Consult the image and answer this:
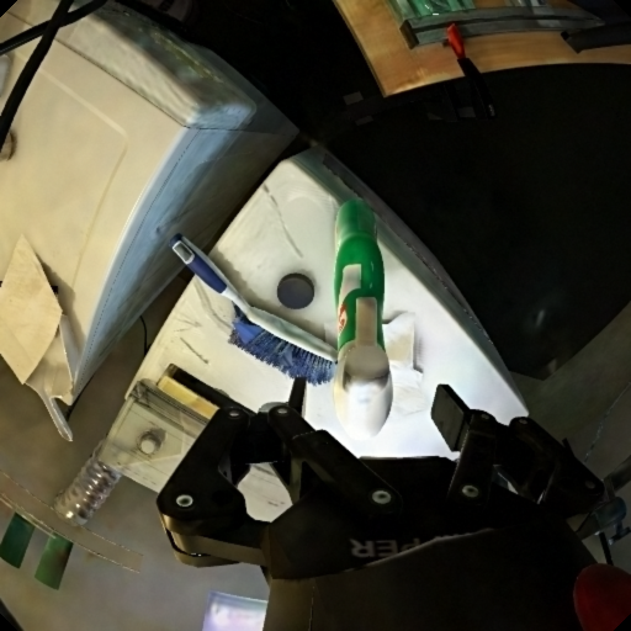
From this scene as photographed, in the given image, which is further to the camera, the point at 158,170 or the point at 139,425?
the point at 139,425

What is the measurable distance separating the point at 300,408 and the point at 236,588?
997 millimetres

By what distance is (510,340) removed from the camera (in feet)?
5.270

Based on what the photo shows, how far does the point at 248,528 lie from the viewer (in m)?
0.063

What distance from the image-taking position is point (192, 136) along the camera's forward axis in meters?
0.251

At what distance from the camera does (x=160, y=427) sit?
1.694 feet

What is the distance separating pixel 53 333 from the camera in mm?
346

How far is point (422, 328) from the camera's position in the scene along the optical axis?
0.438 meters

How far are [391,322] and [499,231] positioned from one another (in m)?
1.224

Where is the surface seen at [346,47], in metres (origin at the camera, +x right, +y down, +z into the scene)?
(0.126, -1.075, 0.853)

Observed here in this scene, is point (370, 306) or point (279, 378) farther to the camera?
point (279, 378)

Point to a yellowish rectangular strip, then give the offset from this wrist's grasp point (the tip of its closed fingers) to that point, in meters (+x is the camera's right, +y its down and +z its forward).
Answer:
(180,393), offset (-0.292, 0.107, 0.356)

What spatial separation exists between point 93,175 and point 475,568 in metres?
0.399

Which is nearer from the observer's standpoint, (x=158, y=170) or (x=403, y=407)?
(x=158, y=170)

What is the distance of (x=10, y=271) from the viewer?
305mm

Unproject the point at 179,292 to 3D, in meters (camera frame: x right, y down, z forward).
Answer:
(-0.687, -0.115, 1.398)

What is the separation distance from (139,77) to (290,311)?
360mm

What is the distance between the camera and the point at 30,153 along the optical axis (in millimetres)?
218
